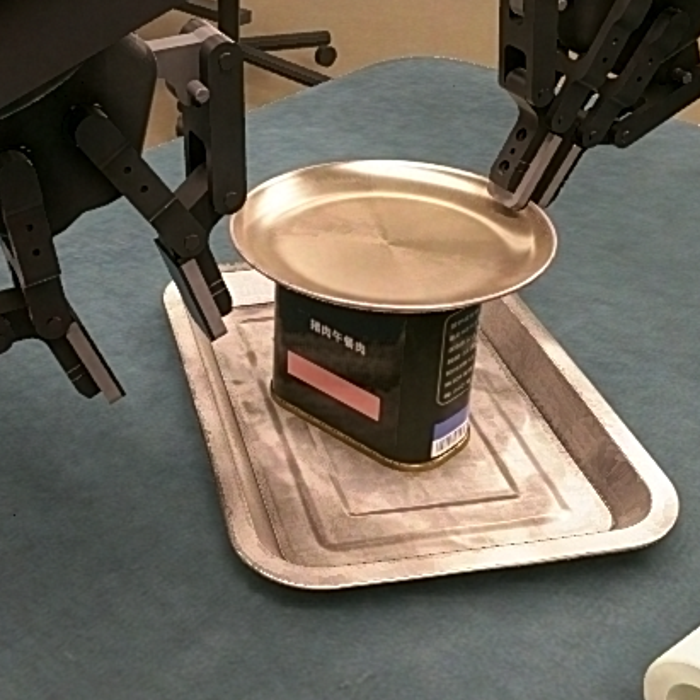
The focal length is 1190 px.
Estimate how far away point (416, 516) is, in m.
0.509
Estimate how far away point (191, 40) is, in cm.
36.9
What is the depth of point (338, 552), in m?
0.492
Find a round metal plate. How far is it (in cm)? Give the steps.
Pixel: (350, 223)
Endpoints: (229, 236), (556, 236)
Size in pixels = 556 − 229 = 327 px
True size ≈ 14.1 cm
Depth = focal length × true size / size in pixels = 1190 × 14.1 / 327 = 51.3 cm
